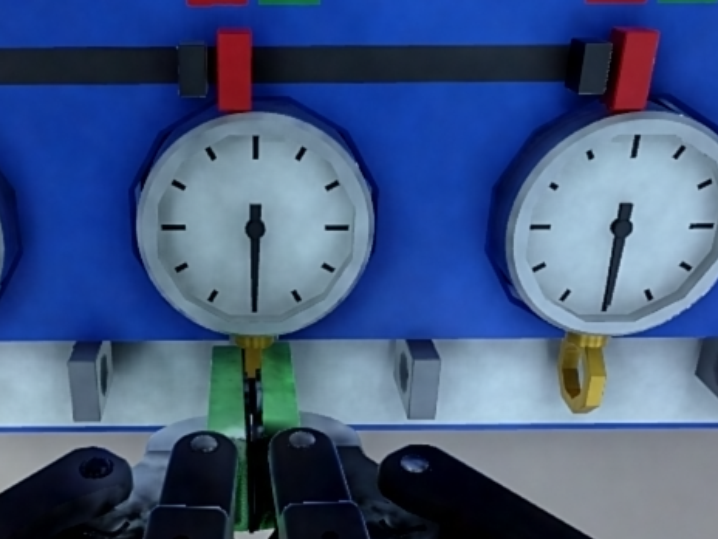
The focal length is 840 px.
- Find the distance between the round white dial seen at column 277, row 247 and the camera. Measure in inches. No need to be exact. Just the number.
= 7
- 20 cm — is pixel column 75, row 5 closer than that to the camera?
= Yes
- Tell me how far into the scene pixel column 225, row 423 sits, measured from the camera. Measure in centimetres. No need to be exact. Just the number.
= 15
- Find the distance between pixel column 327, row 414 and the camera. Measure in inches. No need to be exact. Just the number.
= 8
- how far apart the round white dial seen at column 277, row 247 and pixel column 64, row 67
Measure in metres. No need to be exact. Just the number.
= 0.05
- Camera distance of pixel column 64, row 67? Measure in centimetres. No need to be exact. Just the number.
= 15
